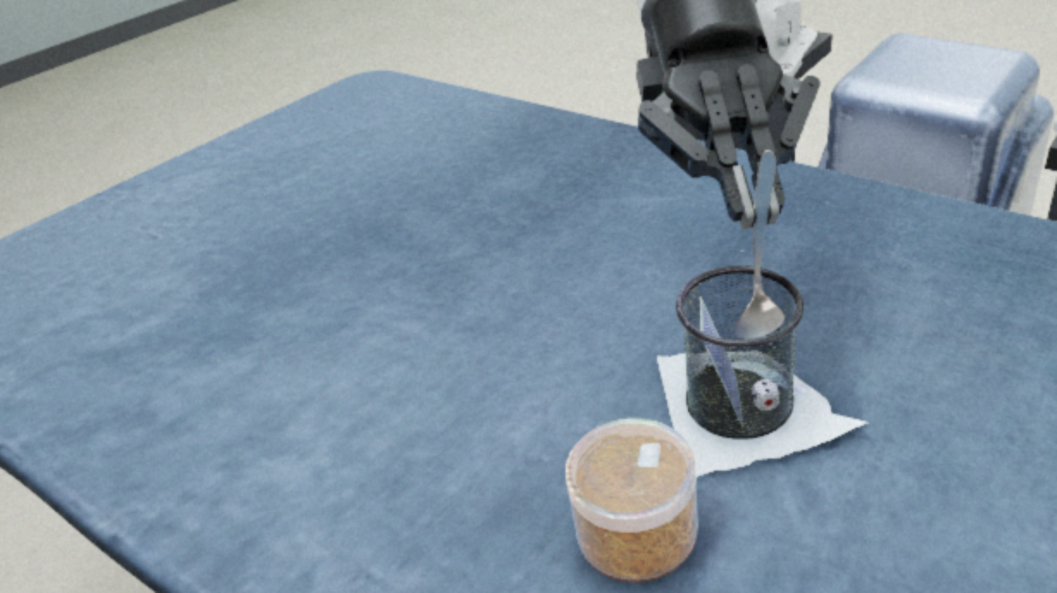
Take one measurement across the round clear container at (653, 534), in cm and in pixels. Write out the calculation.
Real size ≈ 7.6 cm
Edge pixels: (579, 546), (698, 528)
Size in the image = √((698 − 579)² + (546 − 528)²) = 120 px
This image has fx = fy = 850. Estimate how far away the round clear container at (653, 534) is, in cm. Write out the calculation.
Depth = focal length × real size / size in the image = 850 × 7.6 / 120 = 53.8 cm
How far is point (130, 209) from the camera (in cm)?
98.0
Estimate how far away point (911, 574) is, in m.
0.53
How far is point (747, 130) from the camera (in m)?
0.58
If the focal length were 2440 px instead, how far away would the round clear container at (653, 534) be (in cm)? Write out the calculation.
Depth = focal length × real size / size in the image = 2440 × 7.6 / 120 = 154.5 cm
